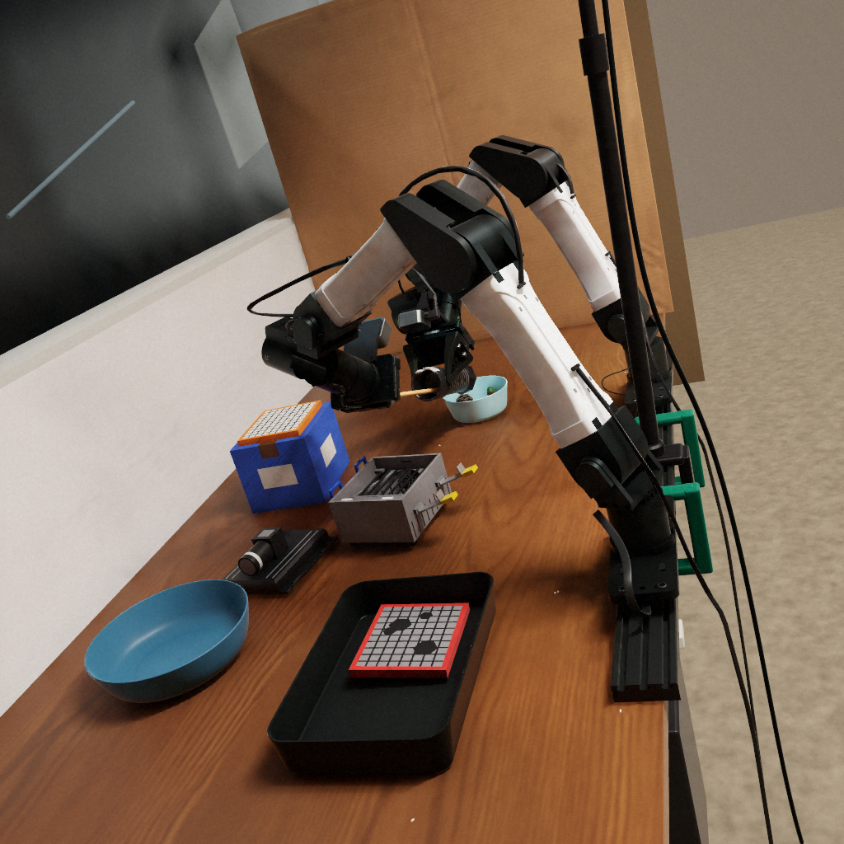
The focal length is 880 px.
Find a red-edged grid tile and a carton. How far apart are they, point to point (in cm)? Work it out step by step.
Red-edged grid tile: pixel (399, 647), depth ≈ 94.5 cm
Carton: pixel (282, 487), depth ≈ 140.4 cm
Difference across the image ≈ 24.2 cm
Depth difference = 140.4 - 94.5 = 45.9 cm
Total distance = √(difference across the image² + depth difference²) = √(24.2² + 45.9²) = 51.9 cm
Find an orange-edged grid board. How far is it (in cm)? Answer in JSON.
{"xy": [260, 430], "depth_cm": 141.6}
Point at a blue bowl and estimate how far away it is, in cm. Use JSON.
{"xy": [124, 656], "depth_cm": 109.9}
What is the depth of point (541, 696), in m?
0.85
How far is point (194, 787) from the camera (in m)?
0.86
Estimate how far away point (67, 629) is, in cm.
119.1
